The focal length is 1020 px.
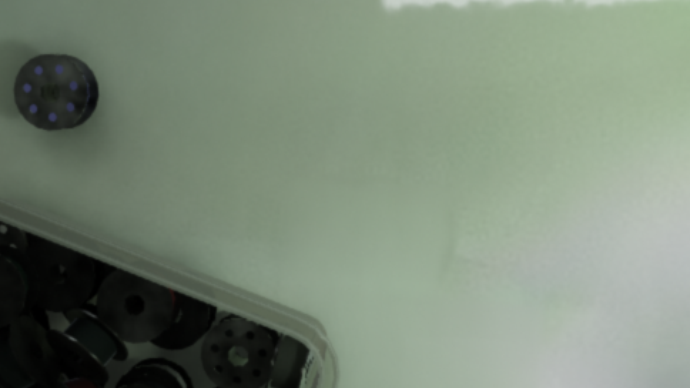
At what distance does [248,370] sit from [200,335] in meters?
0.016

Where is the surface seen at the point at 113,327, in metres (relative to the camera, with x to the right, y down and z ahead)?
(-0.062, 0.036, 0.274)

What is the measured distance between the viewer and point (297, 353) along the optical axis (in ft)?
0.887

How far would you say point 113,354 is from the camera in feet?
0.913

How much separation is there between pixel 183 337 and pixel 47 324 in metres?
0.043

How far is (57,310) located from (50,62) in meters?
0.067

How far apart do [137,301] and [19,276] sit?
3.3 centimetres

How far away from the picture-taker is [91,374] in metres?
0.278

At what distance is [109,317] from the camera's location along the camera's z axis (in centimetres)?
27.3

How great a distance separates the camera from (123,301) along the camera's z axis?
272 mm

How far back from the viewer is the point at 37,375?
27.0 centimetres

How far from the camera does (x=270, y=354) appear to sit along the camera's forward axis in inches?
10.95

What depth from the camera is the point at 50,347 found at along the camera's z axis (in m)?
0.284

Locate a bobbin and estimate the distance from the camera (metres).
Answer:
(83, 96), 0.279 metres

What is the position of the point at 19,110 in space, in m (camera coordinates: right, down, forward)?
(-0.090, -0.023, 0.282)
